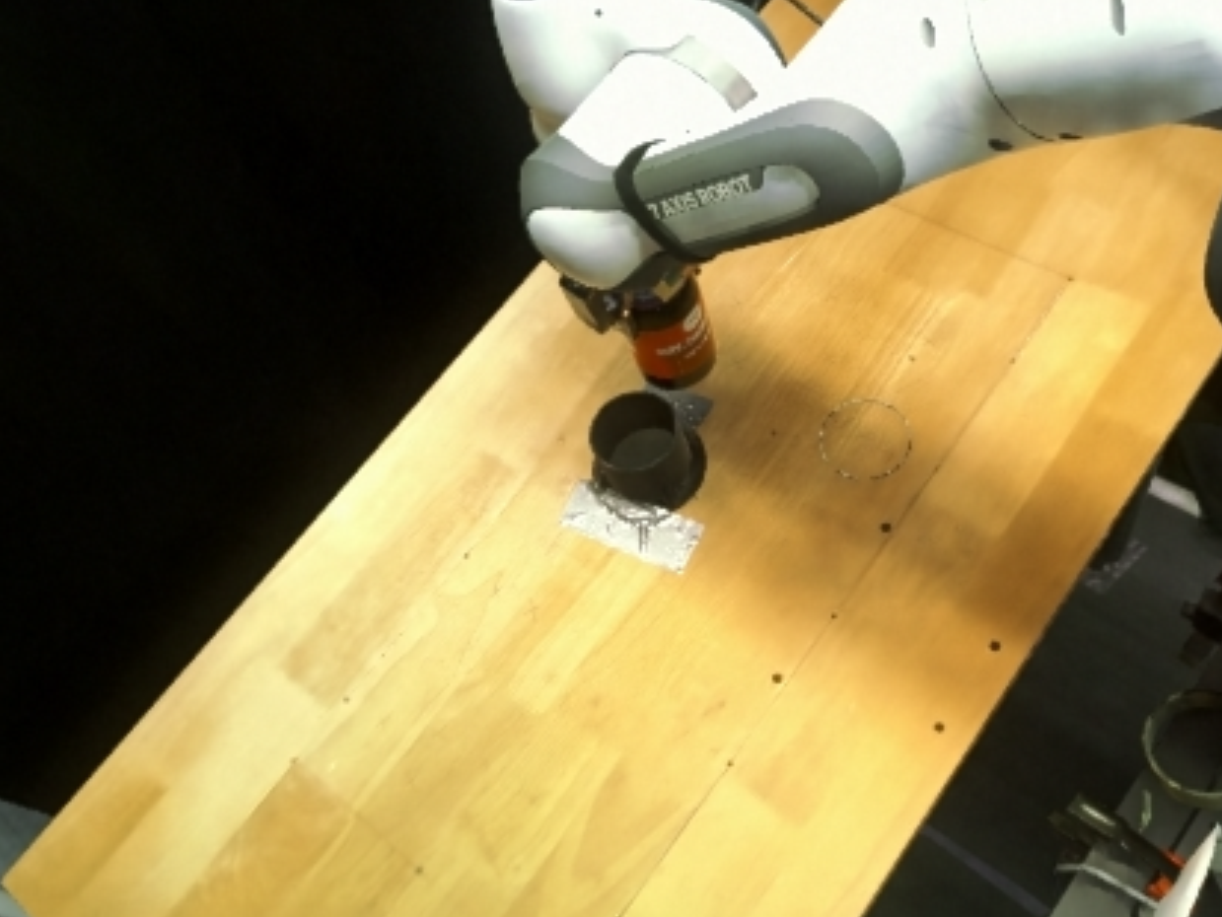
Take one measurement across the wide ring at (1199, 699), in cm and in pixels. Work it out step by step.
Real span ≈ 8.8 cm
Edge pixels: (1205, 689), (1205, 809)
Span in the image = 809 − 689 = 120 px
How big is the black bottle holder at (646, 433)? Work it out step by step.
Real span ≈ 11.1 cm
Edge pixels: (589, 434), (707, 463)
Span in the image = √((707 − 589)² + (463 − 434)²) = 122 px
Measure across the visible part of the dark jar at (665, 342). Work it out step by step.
Real span ≈ 7.0 cm
Edge pixels: (633, 359), (709, 321)
Span in the image = √((709 − 633)² + (359 − 321)²) = 85 px
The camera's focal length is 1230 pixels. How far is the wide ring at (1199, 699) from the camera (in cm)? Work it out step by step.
Distance = focal length × real span / span in the image = 1230 × 8.8 / 120 = 90.2 cm
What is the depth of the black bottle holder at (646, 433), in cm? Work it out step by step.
Distance = focal length × real span / span in the image = 1230 × 11.1 / 122 = 111.9 cm
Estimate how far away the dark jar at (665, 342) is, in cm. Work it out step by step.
Distance = focal length × real span / span in the image = 1230 × 7.0 / 85 = 101.3 cm
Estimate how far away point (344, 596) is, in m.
1.110
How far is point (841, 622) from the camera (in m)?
1.009
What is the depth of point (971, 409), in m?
1.080
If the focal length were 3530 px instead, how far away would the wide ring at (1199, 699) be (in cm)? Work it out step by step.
Distance = focal length × real span / span in the image = 3530 × 8.8 / 120 = 258.9 cm
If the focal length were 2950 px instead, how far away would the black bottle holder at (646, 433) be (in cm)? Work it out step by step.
Distance = focal length × real span / span in the image = 2950 × 11.1 / 122 = 268.4 cm
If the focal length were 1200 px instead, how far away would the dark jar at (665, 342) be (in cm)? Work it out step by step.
Distance = focal length × real span / span in the image = 1200 × 7.0 / 85 = 98.8 cm
